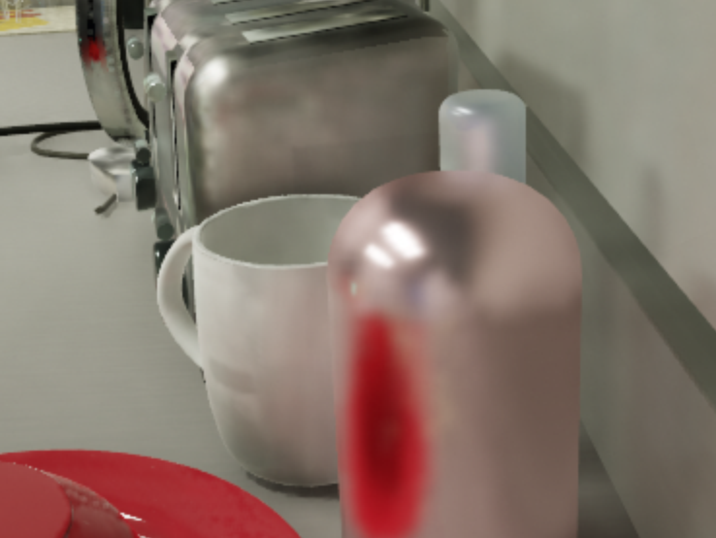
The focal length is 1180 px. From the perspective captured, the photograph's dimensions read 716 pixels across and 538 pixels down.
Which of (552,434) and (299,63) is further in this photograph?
(299,63)

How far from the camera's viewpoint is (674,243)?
484 mm

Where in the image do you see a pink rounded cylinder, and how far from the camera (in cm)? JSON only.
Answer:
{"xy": [488, 422], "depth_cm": 40.2}

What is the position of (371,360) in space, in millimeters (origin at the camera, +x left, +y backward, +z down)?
(-4, -405, 31)

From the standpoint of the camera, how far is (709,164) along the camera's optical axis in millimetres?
437

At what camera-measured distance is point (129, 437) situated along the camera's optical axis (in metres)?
0.582

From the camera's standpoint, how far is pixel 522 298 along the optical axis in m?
0.390

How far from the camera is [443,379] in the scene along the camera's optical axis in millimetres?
396

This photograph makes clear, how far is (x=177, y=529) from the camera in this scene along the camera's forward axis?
0.479 meters

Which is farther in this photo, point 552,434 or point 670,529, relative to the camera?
point 670,529

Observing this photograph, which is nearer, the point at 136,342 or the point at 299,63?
the point at 299,63

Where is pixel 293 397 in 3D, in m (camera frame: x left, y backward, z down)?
(0.027, -0.500, 0.054)

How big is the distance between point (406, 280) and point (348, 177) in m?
0.218

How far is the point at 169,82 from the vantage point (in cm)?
63.5

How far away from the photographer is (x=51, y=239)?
85.4cm

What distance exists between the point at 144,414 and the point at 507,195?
27.2 centimetres

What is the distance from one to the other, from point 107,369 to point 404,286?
0.309 meters

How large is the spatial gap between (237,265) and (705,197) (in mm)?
184
